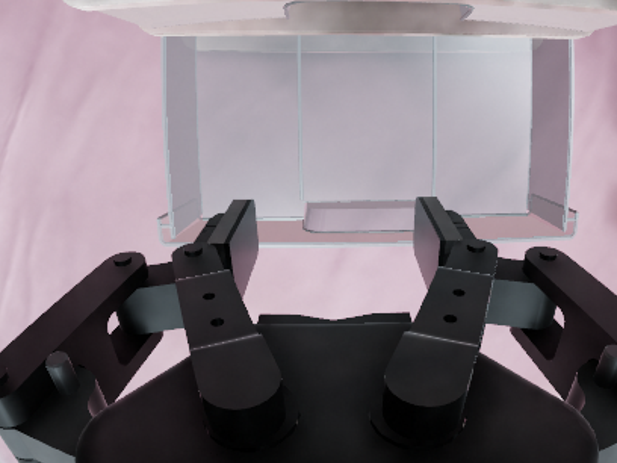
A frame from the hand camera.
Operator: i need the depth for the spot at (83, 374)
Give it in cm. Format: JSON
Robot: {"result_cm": 8.0}
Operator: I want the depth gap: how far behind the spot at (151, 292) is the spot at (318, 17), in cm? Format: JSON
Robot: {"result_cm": 6.0}
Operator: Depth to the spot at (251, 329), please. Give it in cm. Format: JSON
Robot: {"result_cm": 7.5}
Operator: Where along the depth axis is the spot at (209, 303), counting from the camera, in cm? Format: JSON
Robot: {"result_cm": 8.2}
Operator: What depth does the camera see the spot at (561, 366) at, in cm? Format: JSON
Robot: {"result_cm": 8.7}
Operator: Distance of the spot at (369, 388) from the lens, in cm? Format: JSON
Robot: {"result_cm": 6.8}
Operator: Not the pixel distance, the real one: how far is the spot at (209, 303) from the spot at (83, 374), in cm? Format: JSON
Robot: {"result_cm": 3.2}
